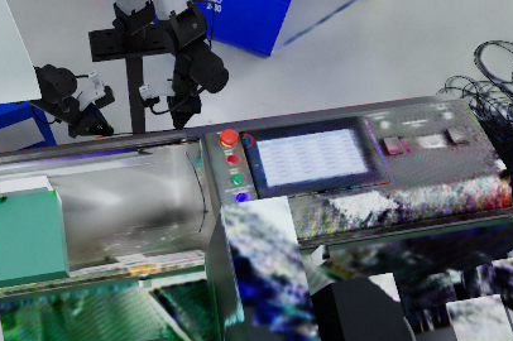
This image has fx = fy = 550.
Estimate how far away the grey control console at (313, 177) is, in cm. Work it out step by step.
True size ≈ 65.4 cm
Edge pixels: (208, 192), (497, 153)
Size in pixels = √((497 − 208)² + (192 − 153)²) = 292 px
Distance = focal length × true size / size in pixels = 550 × 65.4 / 292 = 123.2 cm
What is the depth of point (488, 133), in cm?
213.3
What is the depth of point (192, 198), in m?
1.254
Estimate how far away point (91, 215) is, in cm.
123.1
